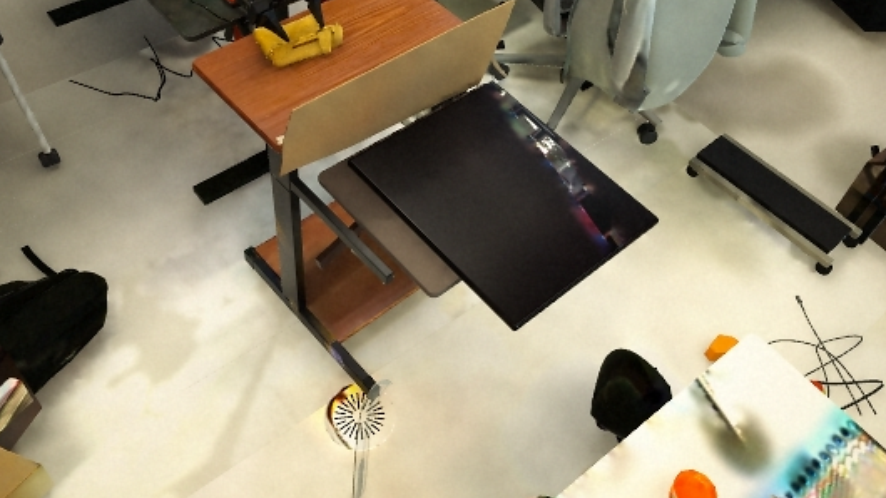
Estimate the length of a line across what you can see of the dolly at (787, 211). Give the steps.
Physical span ≈ 50.0 cm
Endpoints: (704, 148), (834, 247)
Apparent span = √((834 − 704)² + (247 − 148)²) = 163 px
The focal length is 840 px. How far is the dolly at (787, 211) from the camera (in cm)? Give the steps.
Depth = focal length × physical span / apparent span = 840 × 50.0 / 163 = 257.7 cm
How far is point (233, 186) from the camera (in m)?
2.554
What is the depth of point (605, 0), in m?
2.355
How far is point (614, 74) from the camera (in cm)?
236.7
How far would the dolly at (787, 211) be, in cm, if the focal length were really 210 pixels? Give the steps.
Depth = focal length × physical span / apparent span = 210 × 50.0 / 163 = 64.4 cm
